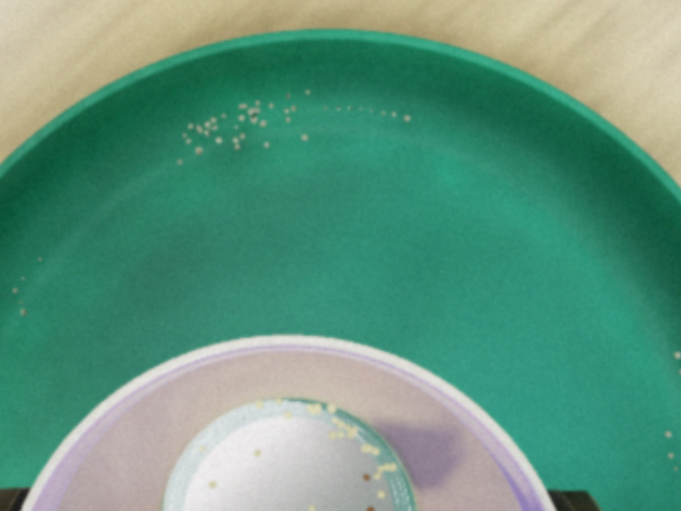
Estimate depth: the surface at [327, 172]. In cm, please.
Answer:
Approx. 22.2 centimeters.
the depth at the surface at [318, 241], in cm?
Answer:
Approx. 22.1 centimeters.
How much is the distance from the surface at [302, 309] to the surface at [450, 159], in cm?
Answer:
Approx. 4.6 centimeters.
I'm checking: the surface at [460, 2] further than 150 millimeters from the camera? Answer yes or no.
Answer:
Yes.
